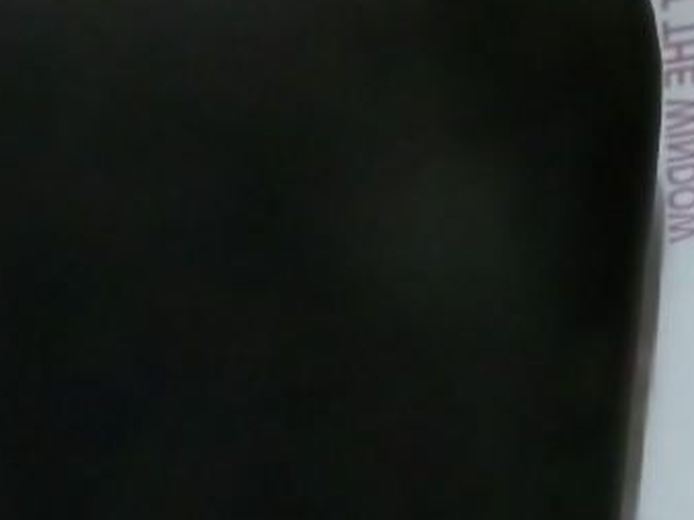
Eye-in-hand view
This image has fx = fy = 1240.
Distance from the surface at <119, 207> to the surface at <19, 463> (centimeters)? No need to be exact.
2
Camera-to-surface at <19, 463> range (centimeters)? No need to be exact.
8
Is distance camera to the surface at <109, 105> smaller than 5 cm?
no
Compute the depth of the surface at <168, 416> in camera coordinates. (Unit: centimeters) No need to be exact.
8
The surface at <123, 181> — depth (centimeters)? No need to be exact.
8
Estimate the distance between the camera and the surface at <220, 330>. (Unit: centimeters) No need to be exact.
8
